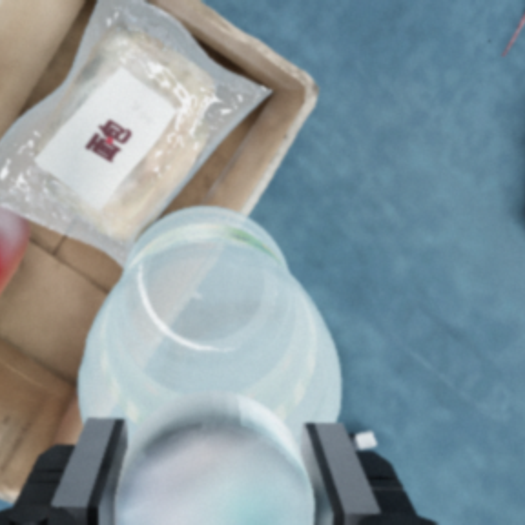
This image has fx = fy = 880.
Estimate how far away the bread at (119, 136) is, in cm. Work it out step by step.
Physical size ≈ 13.6 cm
Opposite edges: (54, 230), (191, 36)
Size in pixels = √((191 - 54)² + (230 - 36)²) = 237 px
Depth = focal length · physical size / size in pixels = 880 · 13.6 / 237 = 50.5 cm
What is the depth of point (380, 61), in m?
0.522
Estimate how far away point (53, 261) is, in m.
0.541
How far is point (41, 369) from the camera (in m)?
0.550
